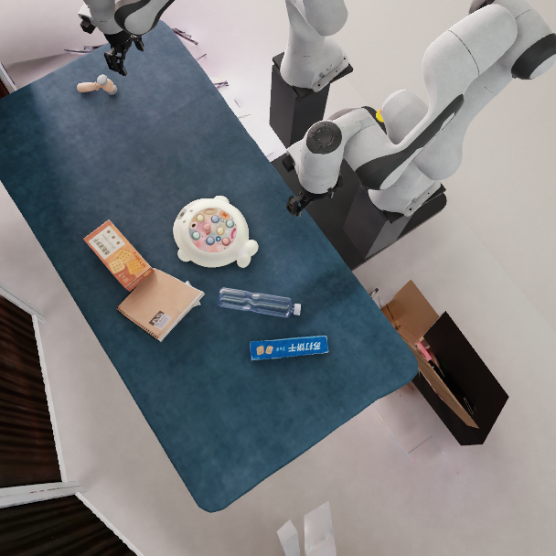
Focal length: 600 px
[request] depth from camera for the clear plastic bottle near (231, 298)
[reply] Roughly 1.67 meters.
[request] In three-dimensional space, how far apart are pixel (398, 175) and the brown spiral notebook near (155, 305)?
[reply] My estimate is 0.77 meters.
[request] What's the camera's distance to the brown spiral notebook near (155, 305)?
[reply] Maybe 1.65 meters.
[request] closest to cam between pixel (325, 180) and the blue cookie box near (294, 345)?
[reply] Pixel (325, 180) is closest.
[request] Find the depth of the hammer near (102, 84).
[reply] 1.84 meters, roughly.
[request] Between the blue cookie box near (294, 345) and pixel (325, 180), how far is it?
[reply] Best guess: 0.54 meters.
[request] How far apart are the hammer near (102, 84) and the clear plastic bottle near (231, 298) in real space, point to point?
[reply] I get 0.78 meters.
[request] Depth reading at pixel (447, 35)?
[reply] The camera is 1.18 meters from pixel (447, 35).
